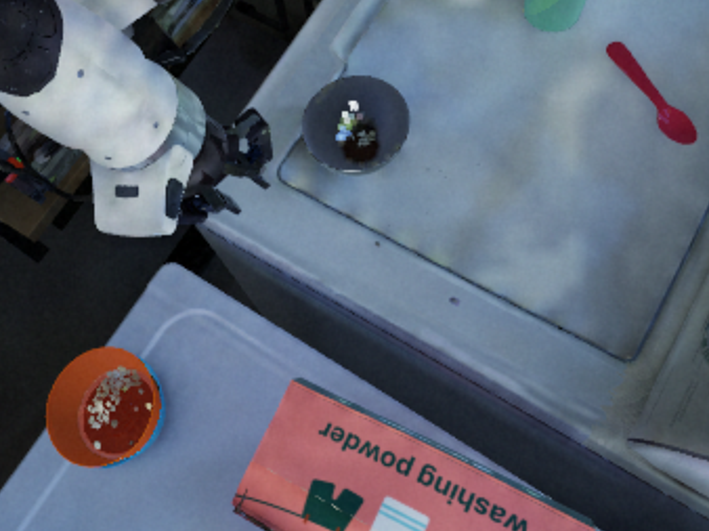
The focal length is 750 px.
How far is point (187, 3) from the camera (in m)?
1.235
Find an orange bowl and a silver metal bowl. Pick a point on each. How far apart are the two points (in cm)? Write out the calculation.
Orange bowl: at (59, 410), depth ≈ 78.5 cm
Silver metal bowl: at (353, 114), depth ≈ 89.7 cm
Difference across the image ≈ 45.1 cm
Depth difference = 89.7 − 78.5 = 11.2 cm
Distance = √(difference across the image² + depth difference²) = √(45.1² + 11.2²) = 46.5 cm
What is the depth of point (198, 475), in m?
0.775
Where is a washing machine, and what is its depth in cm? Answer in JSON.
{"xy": [548, 143], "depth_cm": 85.0}
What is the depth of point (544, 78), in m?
0.883
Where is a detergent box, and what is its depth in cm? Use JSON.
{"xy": [321, 450], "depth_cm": 53.4}
